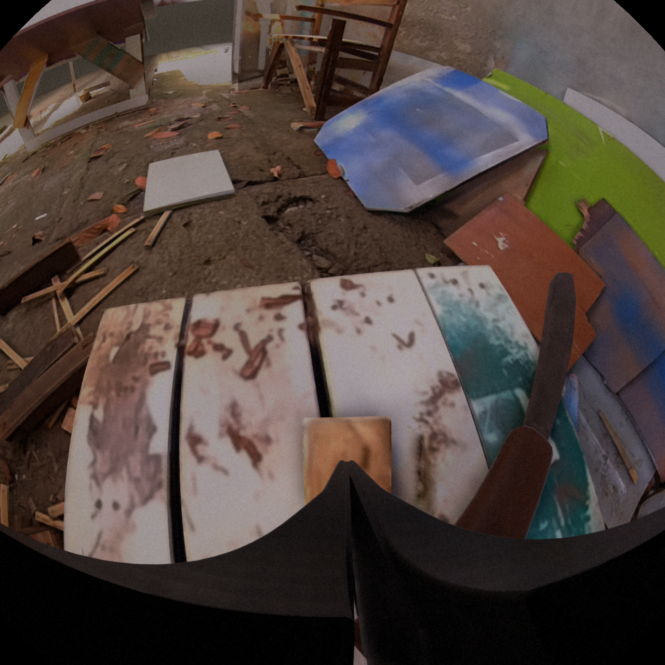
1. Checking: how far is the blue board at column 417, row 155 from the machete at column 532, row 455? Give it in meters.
About 0.943 meters, straight-line.
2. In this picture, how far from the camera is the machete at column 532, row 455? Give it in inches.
That's 4.7 inches.
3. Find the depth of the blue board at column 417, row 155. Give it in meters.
Roughly 0.808 meters.
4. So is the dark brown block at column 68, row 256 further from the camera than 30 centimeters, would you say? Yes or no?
Yes.
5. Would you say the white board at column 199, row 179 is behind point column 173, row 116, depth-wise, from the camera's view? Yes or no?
No.
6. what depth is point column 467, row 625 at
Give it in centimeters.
It's roughly 1.2 centimeters from the lens.
